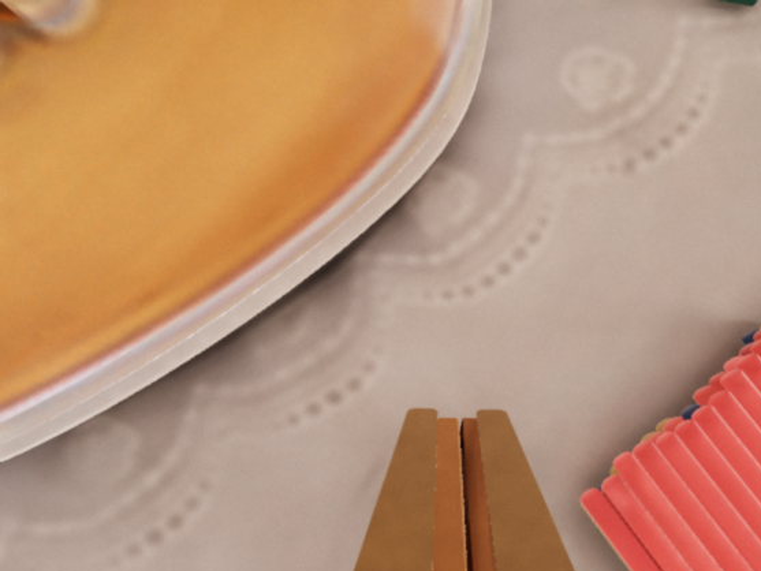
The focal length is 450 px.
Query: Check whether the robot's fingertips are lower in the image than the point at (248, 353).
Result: yes
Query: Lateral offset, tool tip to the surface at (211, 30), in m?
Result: 0.042 m left
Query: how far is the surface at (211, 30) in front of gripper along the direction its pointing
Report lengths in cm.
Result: 3.1 cm
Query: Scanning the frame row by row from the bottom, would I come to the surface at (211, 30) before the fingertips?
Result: no
